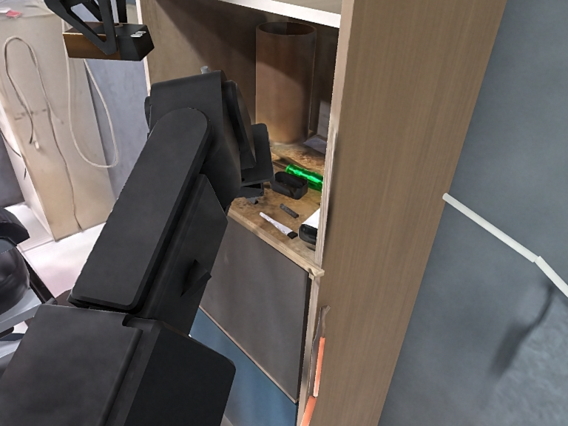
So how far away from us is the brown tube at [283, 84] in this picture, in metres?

Estimated at 0.766 m.

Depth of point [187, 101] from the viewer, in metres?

That's 0.337 m.

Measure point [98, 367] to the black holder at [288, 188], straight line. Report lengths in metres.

Looks like 0.489 m.

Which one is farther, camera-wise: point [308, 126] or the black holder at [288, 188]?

Point [308, 126] is more distant.

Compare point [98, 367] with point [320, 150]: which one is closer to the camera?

It looks like point [98, 367] is nearer.

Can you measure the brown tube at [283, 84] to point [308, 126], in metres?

The distance is about 0.108 m.

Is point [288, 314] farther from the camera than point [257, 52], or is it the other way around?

Point [257, 52] lies farther out.

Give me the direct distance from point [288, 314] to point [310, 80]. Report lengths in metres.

Roughly 0.418 m in a straight line.

